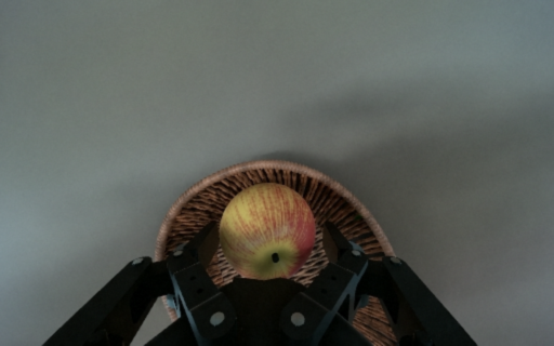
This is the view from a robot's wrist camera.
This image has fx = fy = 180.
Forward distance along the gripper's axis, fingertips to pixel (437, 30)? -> About 2.2 centimetres, forward only.
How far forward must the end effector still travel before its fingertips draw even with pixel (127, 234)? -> 1.9 centimetres.
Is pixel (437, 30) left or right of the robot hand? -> For pixel (437, 30), it's right.
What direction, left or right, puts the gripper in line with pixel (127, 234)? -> That's left.
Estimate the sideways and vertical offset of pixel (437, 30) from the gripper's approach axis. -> Move 14.0 centimetres right and 16.7 centimetres up.
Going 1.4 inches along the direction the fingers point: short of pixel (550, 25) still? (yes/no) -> No.
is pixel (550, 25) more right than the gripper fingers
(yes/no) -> Yes.
